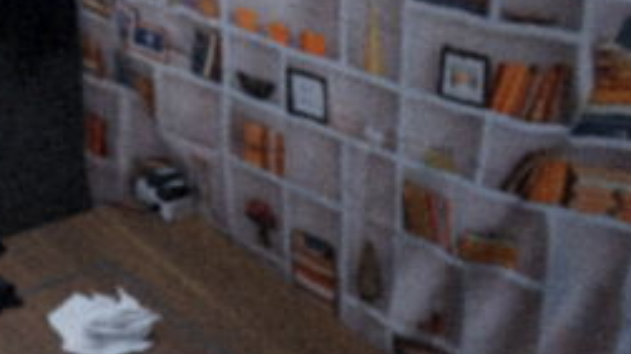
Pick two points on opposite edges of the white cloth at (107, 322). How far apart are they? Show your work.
Physical span ≈ 20.7 cm
Opposite edges: (58, 332), (158, 313)
Apparent span = sqrt((158 - 58)^2 + (332 - 313)^2) = 102 px
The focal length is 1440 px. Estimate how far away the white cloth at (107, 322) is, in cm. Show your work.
Depth = focal length * physical span / apparent span = 1440 * 20.7 / 102 = 292.2 cm
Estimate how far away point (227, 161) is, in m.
3.13
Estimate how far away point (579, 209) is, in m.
2.46
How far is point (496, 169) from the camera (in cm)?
254.4
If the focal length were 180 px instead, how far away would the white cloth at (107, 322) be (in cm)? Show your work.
Depth = focal length * physical span / apparent span = 180 * 20.7 / 102 = 36.5 cm
